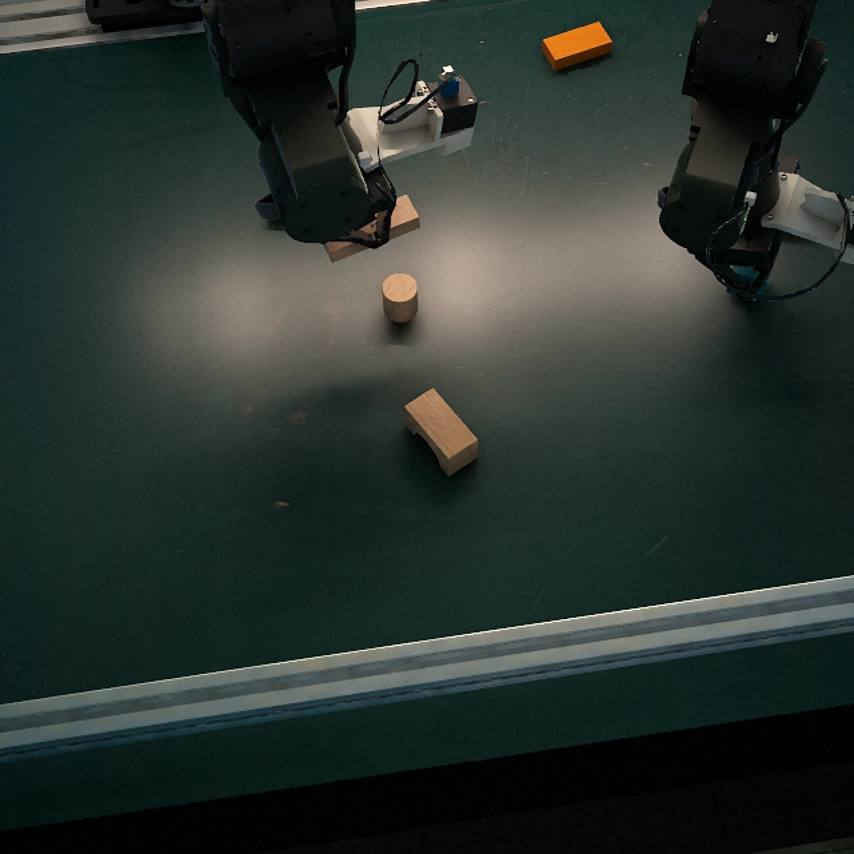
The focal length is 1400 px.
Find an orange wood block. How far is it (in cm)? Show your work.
Position in the image: (586, 50)
Edge pixels: (545, 56), (608, 35)
Span in pixels = sqrt((608 - 545)^2 + (56 - 35)^2) = 66 px
Real span ≈ 6.1 cm
Depth = focal length * real span / span in pixels = 1400 * 6.1 / 66 = 129.4 cm
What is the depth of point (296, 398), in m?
1.13
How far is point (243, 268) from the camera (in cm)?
119.3
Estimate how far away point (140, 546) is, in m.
1.07
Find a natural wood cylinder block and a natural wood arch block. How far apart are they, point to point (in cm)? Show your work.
Natural wood cylinder block: at (406, 296), depth ≈ 113.9 cm
Natural wood arch block: at (434, 424), depth ≈ 108.1 cm
Gap across the image ≈ 10.7 cm
Depth gap = 113.9 - 108.1 = 5.8 cm
Distance = sqrt(gap across the image^2 + depth gap^2) = sqrt(10.7^2 + 5.8^2) = 12.2 cm
